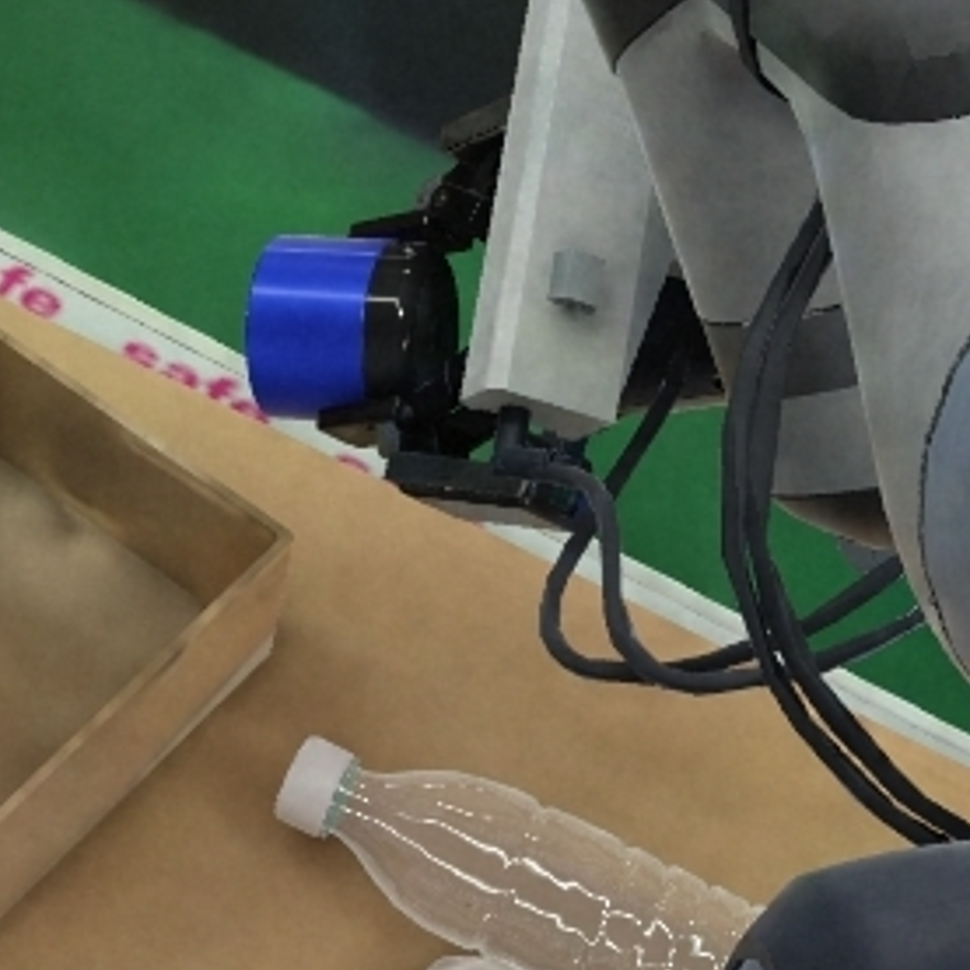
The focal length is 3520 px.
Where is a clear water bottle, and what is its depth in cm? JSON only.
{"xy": [632, 943], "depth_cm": 118.4}
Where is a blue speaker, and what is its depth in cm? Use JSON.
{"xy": [404, 295], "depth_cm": 108.9}
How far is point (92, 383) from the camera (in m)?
1.38
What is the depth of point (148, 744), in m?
1.25
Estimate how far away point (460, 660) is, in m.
1.31
